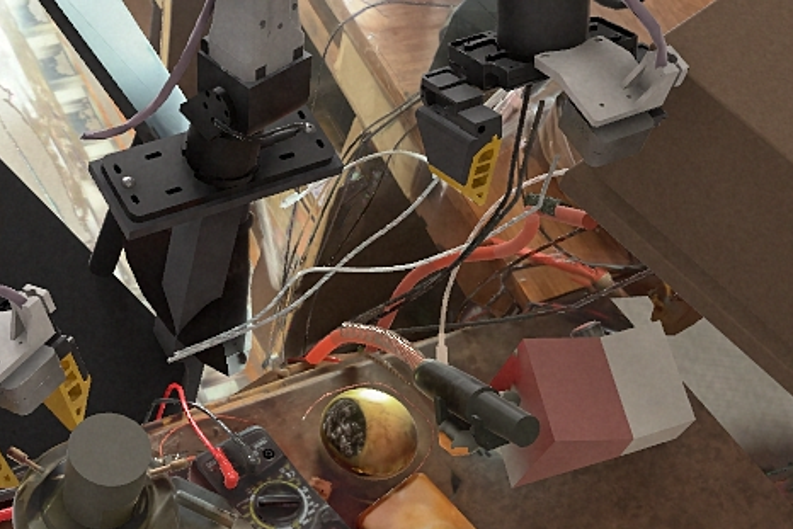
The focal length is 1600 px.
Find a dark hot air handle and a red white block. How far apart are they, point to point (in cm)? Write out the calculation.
Dark hot air handle: at (523, 432), depth: about 113.0 cm
Red white block: at (599, 420), depth: about 116.5 cm
Difference in the image plane: about 6.2 cm
Depth difference = 116.5 - 113.0 = 3.5 cm
Total distance = sqrt(difference in the image plane^2 + depth difference^2) = sqrt(6.2^2 + 3.5^2) = 7.1 cm
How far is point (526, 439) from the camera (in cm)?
113.3
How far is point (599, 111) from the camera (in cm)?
92.9
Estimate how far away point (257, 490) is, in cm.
117.5
